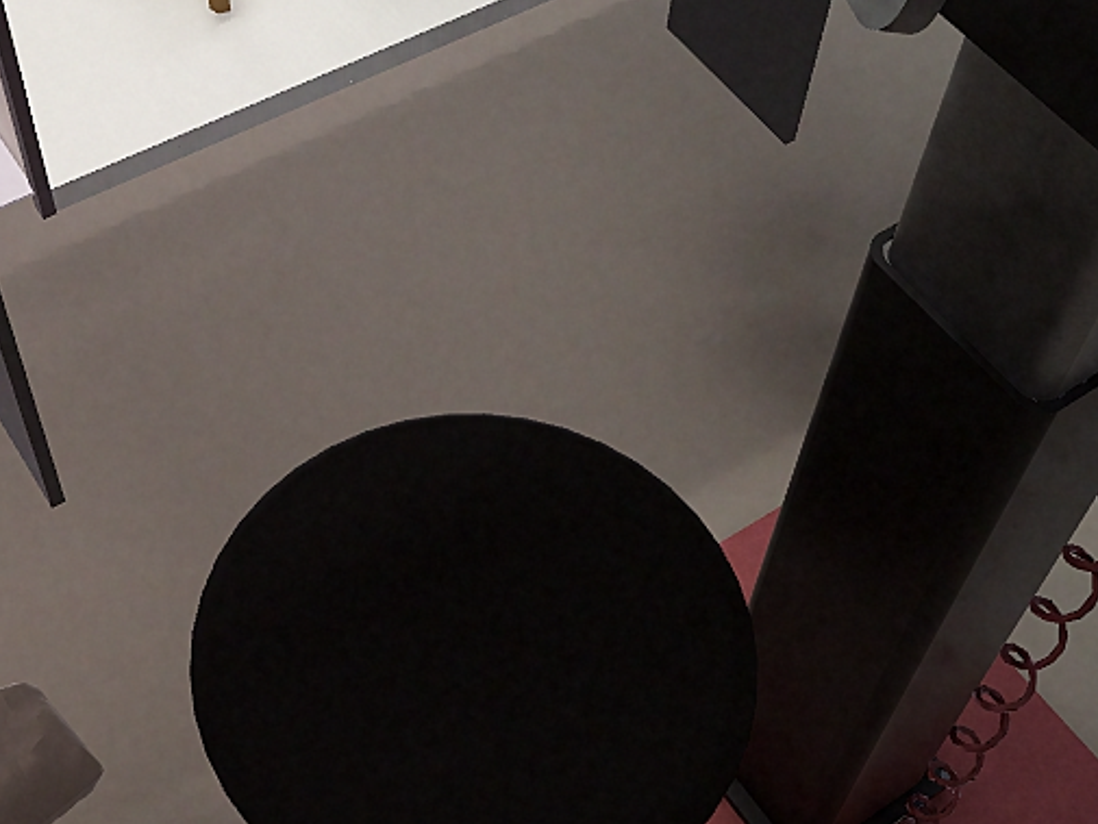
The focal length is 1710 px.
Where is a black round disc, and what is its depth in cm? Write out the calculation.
Pixel: (590, 657)
Edge pixels: (191, 653), (756, 653)
Size in the image = 756 - 191 = 565 px
Real size ≈ 42.2 cm
Depth = focal length × real size / size in the image = 1710 × 42.2 / 565 = 127.7 cm
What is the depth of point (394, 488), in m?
1.345
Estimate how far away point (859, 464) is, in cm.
117.4
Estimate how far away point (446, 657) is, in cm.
125.5
